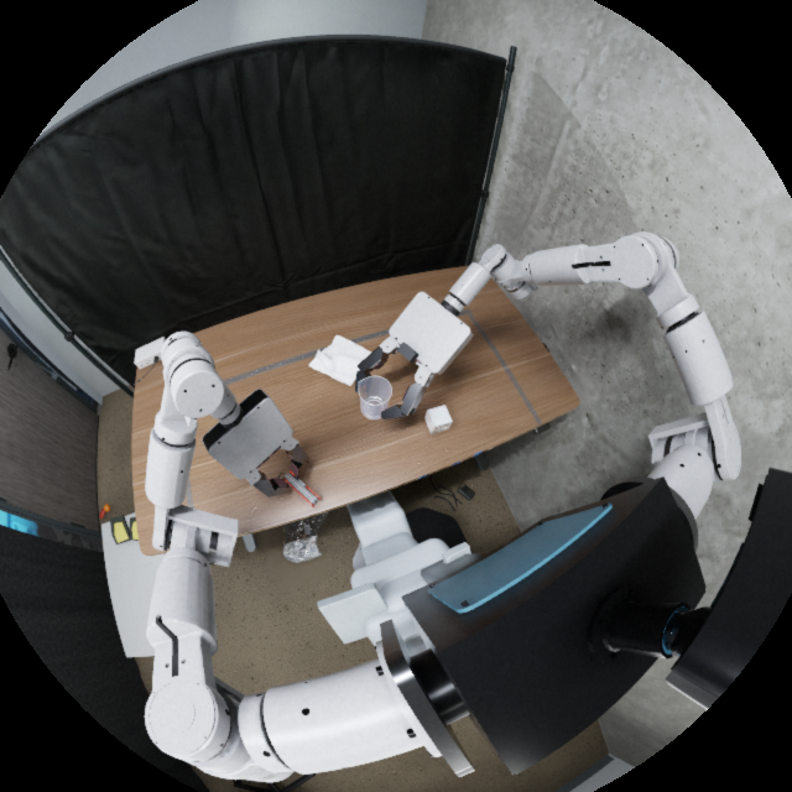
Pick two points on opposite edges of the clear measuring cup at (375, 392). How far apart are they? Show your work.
Actual size ≈ 10.3 cm
Edge pixels: (375, 376), (375, 419)
Size in the image = 419 - 376 = 43 px
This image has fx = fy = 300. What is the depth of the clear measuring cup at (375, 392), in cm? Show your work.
Depth = focal length * actual size / size in the image = 300 * 10.3 / 43 = 71.9 cm
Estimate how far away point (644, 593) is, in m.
0.171
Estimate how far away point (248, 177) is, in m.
0.591
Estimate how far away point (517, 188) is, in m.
0.848
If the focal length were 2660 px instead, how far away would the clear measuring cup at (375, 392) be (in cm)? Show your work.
Depth = focal length * actual size / size in the image = 2660 * 10.3 / 43 = 637.2 cm
